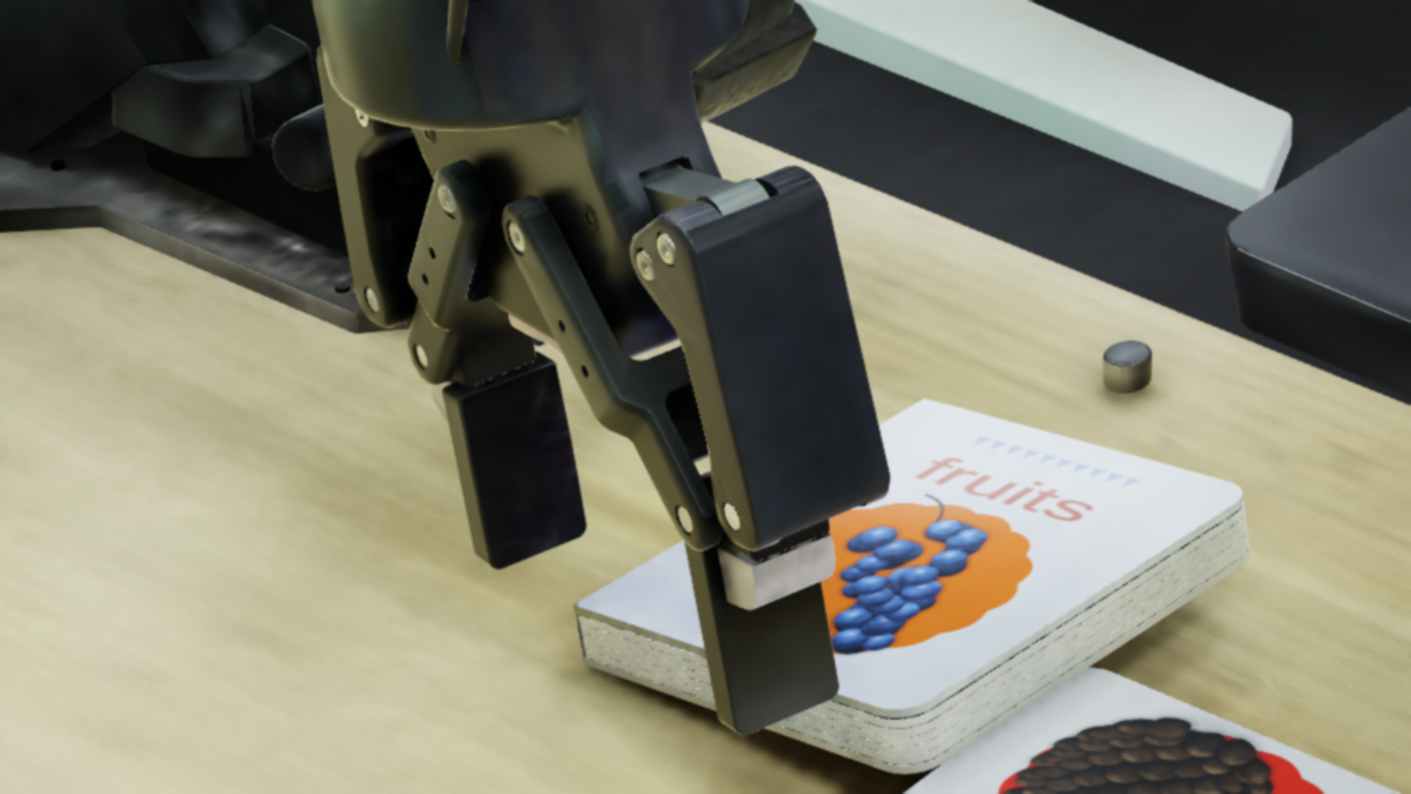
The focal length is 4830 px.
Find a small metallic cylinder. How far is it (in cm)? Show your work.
Pixel: (1137, 371)
Opposite edges: (1127, 340), (1127, 393)
Span in the image = 393 - 340 = 53 px
Actual span ≈ 1.2 cm
Distance from the camera = focal length × actual span / span in the image = 4830 × 1.2 / 53 = 109.4 cm
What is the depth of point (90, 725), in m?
0.914
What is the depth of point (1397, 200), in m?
1.078
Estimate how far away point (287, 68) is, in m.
1.050
